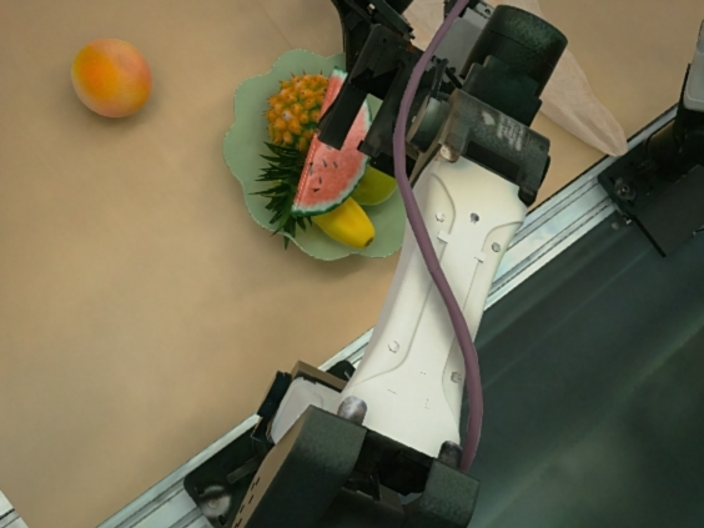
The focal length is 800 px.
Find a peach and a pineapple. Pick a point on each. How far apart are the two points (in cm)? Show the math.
Peach: pixel (104, 66), depth ≈ 76.8 cm
Pineapple: pixel (297, 100), depth ≈ 79.8 cm
Difference across the image ≈ 18.4 cm
Depth difference = 79.8 - 76.8 = 3.0 cm
Straight-line distance = √(difference across the image² + depth difference²) = √(18.4² + 3.0²) = 18.6 cm
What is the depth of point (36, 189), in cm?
78.9
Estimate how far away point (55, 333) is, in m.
0.759
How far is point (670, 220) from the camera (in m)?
1.010
